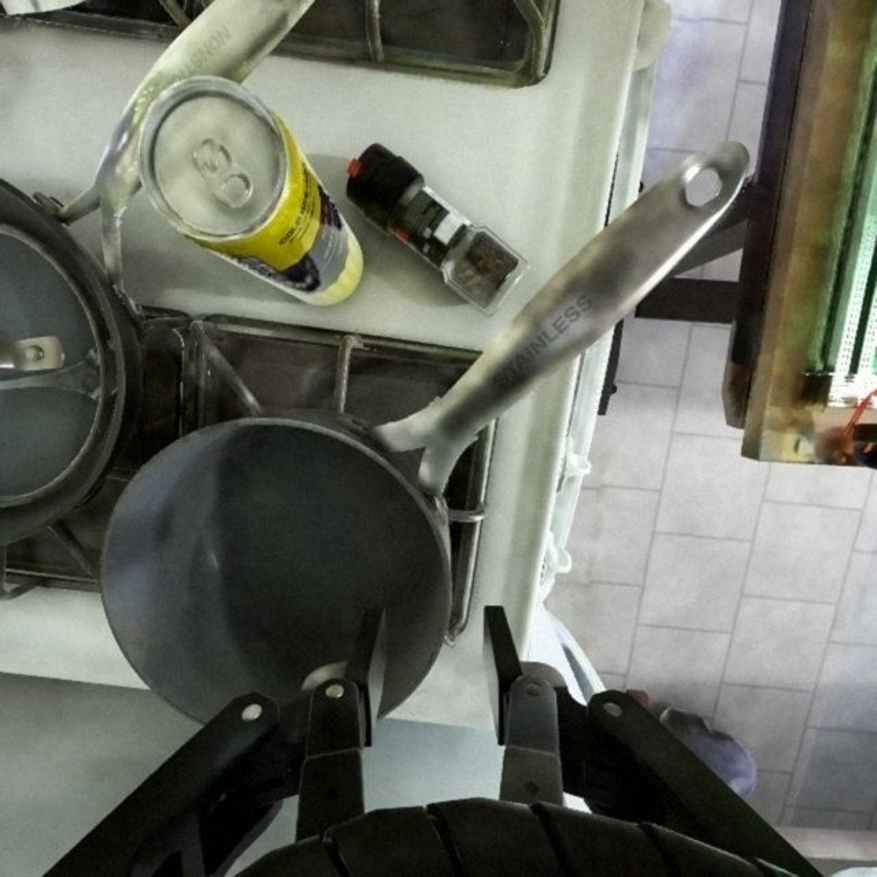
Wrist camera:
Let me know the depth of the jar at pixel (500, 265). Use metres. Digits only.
0.250

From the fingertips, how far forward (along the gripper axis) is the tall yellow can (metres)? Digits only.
0.024

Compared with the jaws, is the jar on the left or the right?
right

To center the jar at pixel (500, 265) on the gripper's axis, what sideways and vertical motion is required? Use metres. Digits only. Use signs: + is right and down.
0.038, -0.154

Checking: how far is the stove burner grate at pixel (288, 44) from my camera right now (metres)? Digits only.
0.266

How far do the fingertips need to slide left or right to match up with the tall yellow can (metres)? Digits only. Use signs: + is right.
-0.068

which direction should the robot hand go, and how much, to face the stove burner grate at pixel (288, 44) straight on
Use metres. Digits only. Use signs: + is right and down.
-0.094, -0.296

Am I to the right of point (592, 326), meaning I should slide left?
no

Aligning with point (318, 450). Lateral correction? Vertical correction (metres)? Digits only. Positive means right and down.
-0.076, -0.042

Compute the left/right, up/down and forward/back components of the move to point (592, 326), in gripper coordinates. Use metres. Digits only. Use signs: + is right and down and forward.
0.057, -0.109, 0.017

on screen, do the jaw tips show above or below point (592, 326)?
below

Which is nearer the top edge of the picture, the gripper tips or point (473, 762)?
the gripper tips

